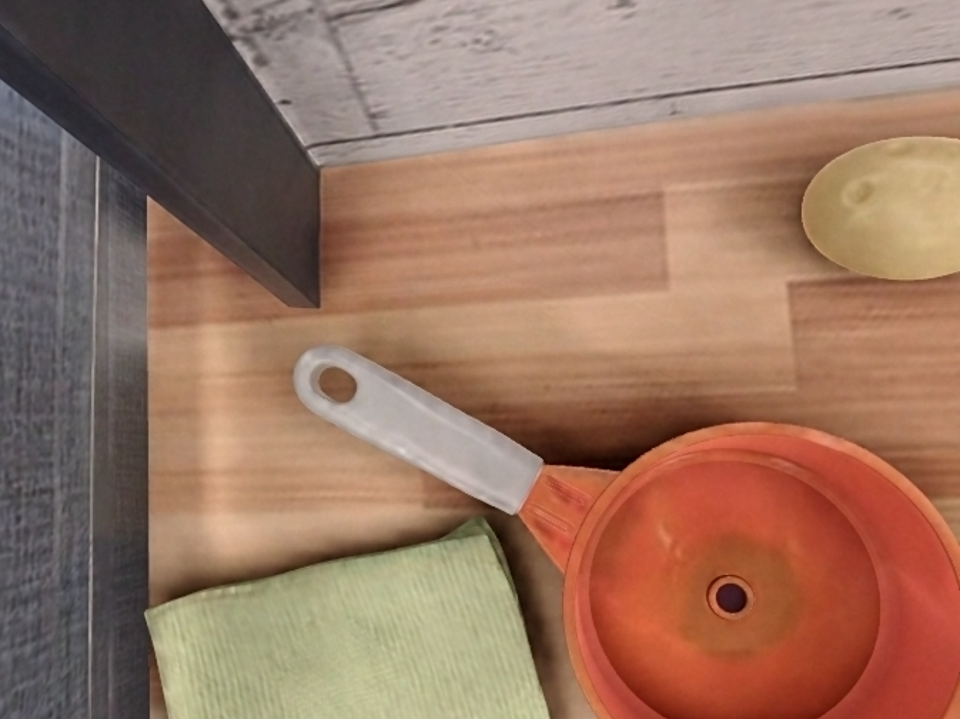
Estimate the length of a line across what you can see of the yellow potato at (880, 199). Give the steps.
Real size ≈ 3.1 cm
Edge pixels: (880, 141), (880, 277)
Size in pixels = 277 - 141 = 136 px
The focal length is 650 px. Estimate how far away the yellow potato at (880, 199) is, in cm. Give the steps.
Distance from the camera = focal length * real size / size in pixels = 650 * 3.1 / 136 = 14.8 cm
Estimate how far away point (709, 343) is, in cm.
17.9
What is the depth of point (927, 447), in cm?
16.8
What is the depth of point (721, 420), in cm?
17.7
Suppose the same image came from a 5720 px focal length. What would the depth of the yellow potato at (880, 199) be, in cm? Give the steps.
Distance from the camera = focal length * real size / size in pixels = 5720 * 3.1 / 136 = 130.4 cm
